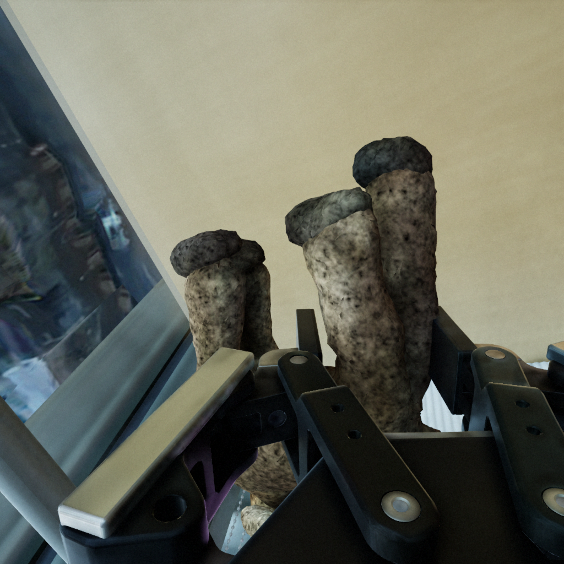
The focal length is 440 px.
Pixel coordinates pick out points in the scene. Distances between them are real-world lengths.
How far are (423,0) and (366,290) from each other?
249mm

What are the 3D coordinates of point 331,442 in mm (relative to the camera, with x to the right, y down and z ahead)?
(9, 30, 84)

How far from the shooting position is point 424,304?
0.493 ft

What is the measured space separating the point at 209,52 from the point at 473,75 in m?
0.19

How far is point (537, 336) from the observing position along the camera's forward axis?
381mm

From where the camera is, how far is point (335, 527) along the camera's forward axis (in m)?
0.07

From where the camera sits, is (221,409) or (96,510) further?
(221,409)

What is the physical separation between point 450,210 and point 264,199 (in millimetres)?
150

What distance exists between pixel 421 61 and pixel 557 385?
0.26 meters

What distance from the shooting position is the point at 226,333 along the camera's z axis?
0.551ft

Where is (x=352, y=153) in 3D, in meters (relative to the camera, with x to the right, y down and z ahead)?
(0.054, -0.099, 0.340)

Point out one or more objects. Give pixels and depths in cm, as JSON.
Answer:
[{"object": "brown plush toy", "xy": [378, 252], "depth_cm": 13.6}]

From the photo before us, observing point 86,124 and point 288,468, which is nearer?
point 288,468

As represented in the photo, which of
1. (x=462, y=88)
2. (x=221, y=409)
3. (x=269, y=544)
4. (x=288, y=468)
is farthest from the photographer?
(x=462, y=88)

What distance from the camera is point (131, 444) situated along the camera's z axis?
0.283ft

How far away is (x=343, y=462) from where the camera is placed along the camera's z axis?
3.09 inches

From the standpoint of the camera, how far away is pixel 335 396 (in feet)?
0.32

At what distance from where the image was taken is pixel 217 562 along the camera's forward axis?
2.94 inches
